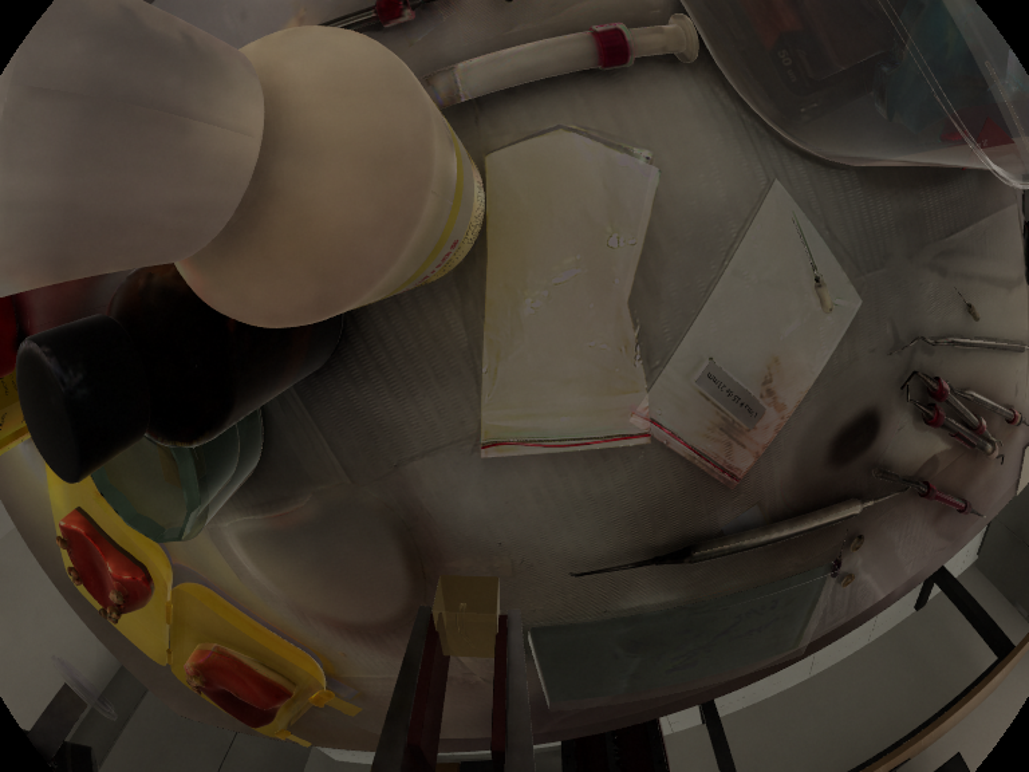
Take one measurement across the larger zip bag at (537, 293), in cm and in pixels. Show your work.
True size ≈ 3.9 cm
Endpoints: (485, 292), (629, 295)
Apparent size = √((629 − 485)² + (295 − 292)²) = 144 px
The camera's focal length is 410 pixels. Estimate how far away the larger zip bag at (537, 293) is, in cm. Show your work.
Depth = focal length × true size / apparent size = 410 × 3.9 / 144 = 11.1 cm
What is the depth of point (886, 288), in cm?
10.5
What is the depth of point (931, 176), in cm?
8.8
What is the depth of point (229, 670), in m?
0.17
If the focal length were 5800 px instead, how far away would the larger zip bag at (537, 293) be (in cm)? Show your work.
Depth = focal length × true size / apparent size = 5800 × 3.9 / 144 = 157.1 cm
